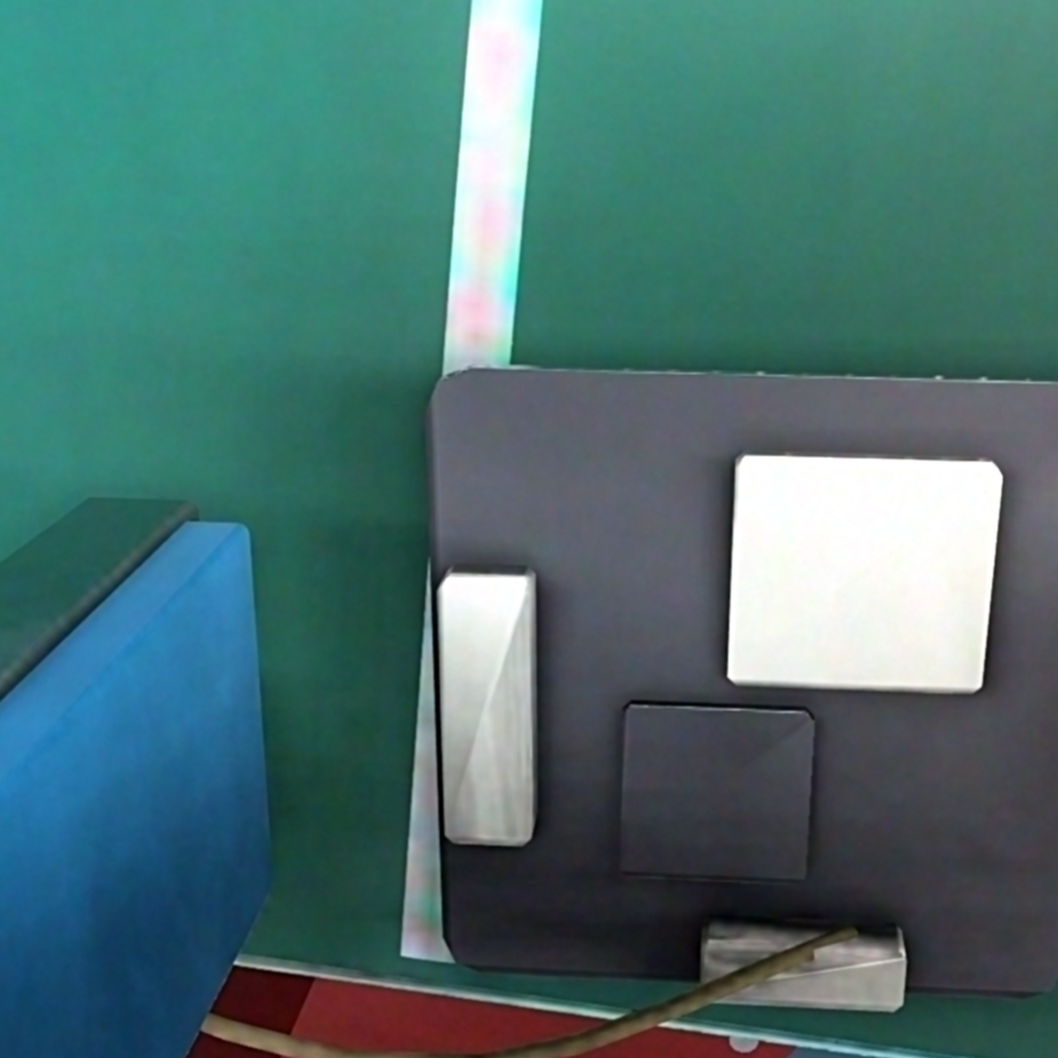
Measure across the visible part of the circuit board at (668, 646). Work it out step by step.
Actual span: about 3.6 cm
Opposite edges: (659, 1024), (676, 369)
Span in pixels = sqrt((676 - 659)^2 + (1024 - 369)^2) = 655 px
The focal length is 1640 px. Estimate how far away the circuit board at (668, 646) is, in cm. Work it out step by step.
Distance = focal length * actual span / span in pixels = 1640 * 3.6 / 655 = 9.0 cm
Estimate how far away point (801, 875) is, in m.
0.097
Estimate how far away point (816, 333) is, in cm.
11.3
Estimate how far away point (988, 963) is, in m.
0.099
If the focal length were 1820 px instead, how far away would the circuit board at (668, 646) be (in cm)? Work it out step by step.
Distance = focal length * actual span / span in pixels = 1820 * 3.6 / 655 = 10.0 cm
